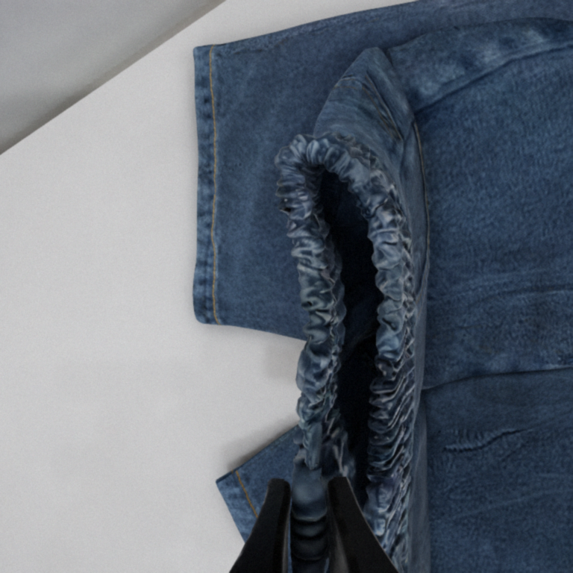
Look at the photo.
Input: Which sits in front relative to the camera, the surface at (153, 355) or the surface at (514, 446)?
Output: Closer: the surface at (514, 446)
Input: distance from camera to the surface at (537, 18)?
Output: About 0.227 meters from the camera.
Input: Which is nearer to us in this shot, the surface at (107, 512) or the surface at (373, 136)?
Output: The surface at (373, 136), by the look of it.
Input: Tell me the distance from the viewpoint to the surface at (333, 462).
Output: About 0.158 meters.
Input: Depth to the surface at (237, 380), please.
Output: I'd say 0.318 meters.
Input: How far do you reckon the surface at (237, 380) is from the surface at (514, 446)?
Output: 0.172 meters
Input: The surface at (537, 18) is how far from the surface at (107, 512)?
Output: That's roughly 0.417 meters.
